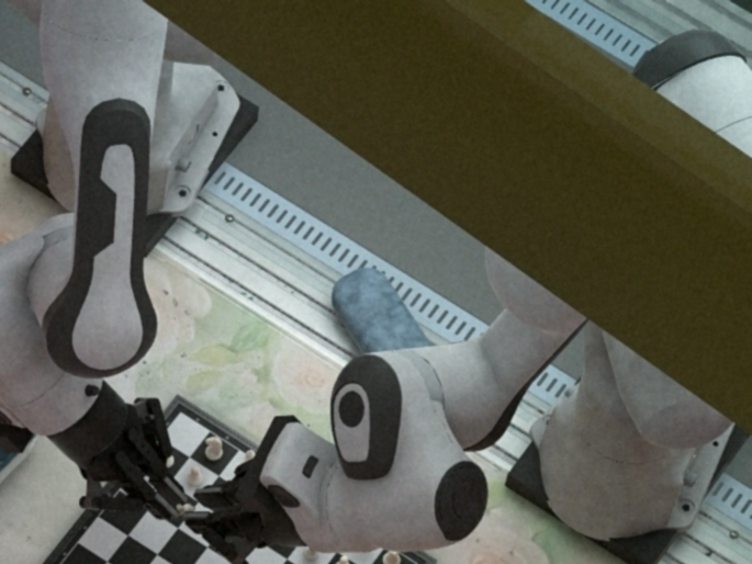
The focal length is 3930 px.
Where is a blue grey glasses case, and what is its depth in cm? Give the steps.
Position in the image: (378, 327)
Edge pixels: (351, 335), (402, 301)
Apparent span = √((402 − 351)² + (335 − 301)²) = 61 px
Real span ≈ 6.2 cm
Distance from the camera = focal length × real span / apparent span = 3930 × 6.2 / 61 = 399.4 cm
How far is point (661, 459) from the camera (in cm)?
376.2
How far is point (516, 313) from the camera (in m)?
3.34
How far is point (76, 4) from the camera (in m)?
3.35
